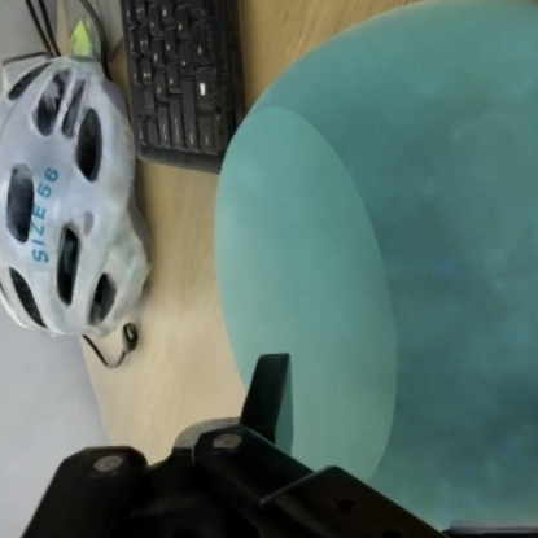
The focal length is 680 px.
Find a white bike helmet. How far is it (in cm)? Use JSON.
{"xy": [46, 169], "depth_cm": 52.3}
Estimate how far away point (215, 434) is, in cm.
11.6
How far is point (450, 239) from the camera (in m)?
0.147
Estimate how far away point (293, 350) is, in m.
0.199
